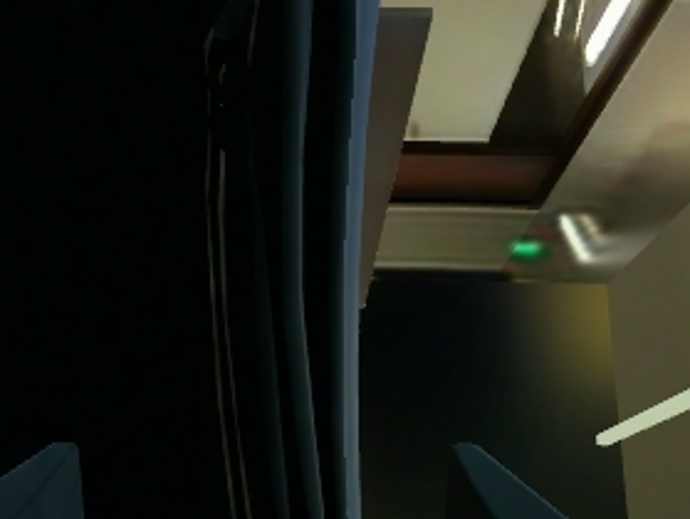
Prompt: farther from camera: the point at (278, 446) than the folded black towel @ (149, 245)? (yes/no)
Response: No

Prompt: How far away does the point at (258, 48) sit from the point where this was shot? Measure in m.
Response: About 0.098 meters

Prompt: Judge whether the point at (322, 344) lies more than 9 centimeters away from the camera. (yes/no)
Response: Yes

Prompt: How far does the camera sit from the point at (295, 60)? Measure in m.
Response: About 0.100 meters

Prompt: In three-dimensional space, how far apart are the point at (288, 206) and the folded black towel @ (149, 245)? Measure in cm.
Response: About 8.7 centimeters

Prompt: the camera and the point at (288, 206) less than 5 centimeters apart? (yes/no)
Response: No

